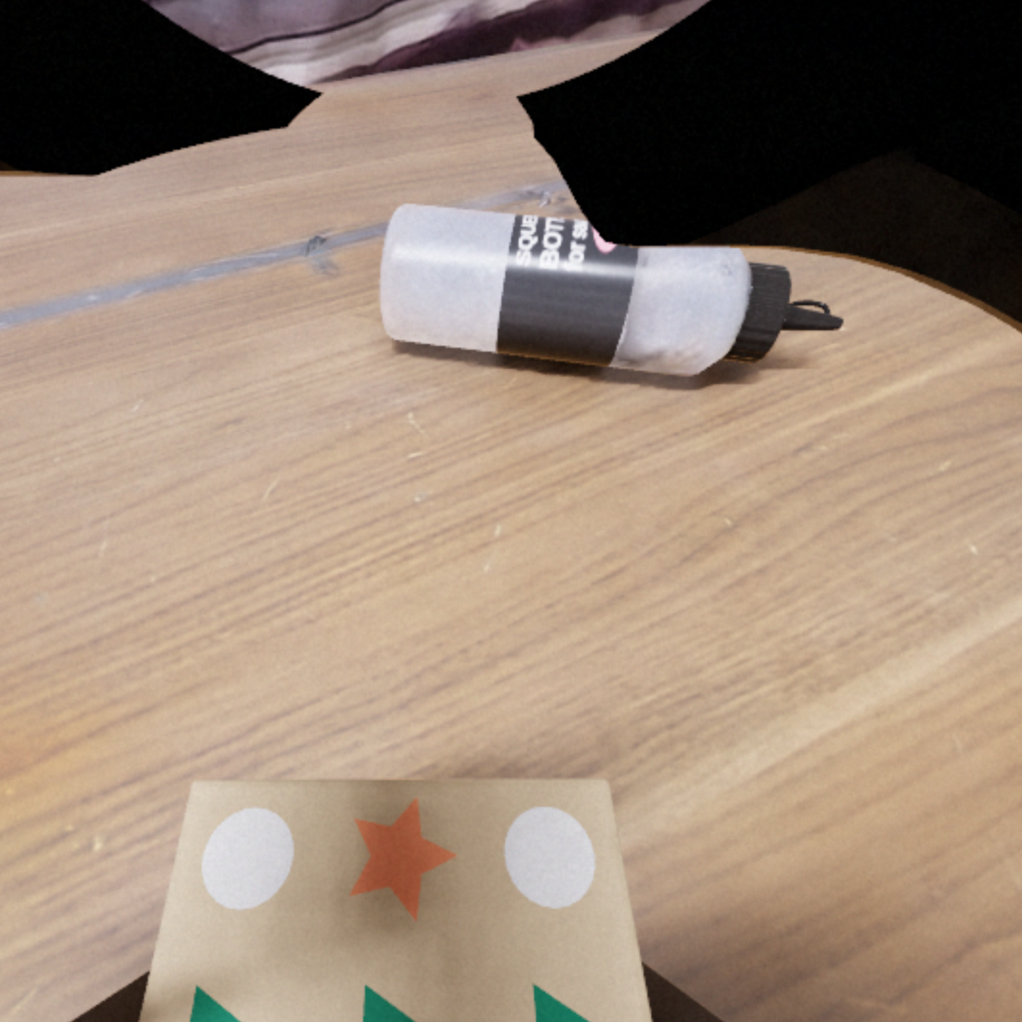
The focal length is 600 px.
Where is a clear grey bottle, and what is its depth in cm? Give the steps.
Position in the image: (511, 271)
Edges: (380, 266), (745, 312)
Size in the image = √((745 - 380)² + (312 - 266)²) = 368 px
Real size ≈ 15.8 cm
Depth = focal length · real size / size in the image = 600 · 15.8 / 368 = 25.8 cm
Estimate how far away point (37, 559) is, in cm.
23.2
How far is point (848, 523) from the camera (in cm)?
24.3
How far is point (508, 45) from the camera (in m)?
0.613
